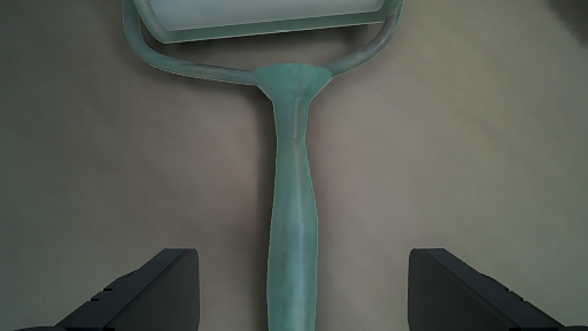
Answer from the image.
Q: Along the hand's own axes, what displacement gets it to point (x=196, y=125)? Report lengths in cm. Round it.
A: Left 5 centimeters, up 4 centimeters, forward 8 centimeters.
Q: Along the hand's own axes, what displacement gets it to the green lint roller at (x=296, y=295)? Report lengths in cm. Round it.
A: Left 0 centimeters, down 2 centimeters, forward 5 centimeters.
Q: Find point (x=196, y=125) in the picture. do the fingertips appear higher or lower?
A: Lower.
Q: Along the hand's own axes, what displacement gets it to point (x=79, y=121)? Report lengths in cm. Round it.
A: Left 10 centimeters, up 4 centimeters, forward 8 centimeters.
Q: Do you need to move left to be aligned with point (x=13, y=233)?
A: Yes.
